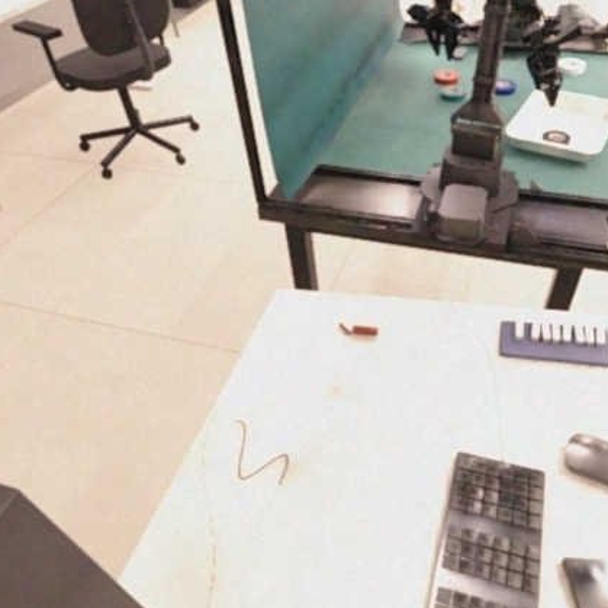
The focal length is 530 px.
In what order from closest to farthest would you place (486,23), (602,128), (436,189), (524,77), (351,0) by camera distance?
(486,23) < (436,189) < (602,128) < (351,0) < (524,77)

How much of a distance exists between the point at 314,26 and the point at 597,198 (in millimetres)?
730

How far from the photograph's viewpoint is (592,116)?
1.350 meters

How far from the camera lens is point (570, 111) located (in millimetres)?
1377

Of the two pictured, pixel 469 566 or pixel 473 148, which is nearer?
pixel 469 566

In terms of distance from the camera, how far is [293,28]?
43.94 inches

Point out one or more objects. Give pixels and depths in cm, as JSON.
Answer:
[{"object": "blue-purple block", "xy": [568, 351], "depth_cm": 82.9}, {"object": "mouse", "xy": [591, 460], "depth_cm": 67.3}]

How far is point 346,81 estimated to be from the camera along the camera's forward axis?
1.470m

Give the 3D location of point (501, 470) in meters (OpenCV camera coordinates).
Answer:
(0.270, 0.227, 0.698)

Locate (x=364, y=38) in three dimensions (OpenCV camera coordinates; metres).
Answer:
(0.186, -0.788, 1.585)

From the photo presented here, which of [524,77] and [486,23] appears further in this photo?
[524,77]

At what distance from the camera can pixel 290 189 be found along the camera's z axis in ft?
3.889

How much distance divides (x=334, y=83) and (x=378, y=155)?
247 millimetres

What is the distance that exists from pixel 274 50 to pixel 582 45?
1.233 metres

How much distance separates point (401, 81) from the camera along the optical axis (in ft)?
5.286

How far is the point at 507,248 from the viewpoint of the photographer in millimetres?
1009

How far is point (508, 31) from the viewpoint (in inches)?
65.32

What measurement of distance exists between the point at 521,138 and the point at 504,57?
622mm
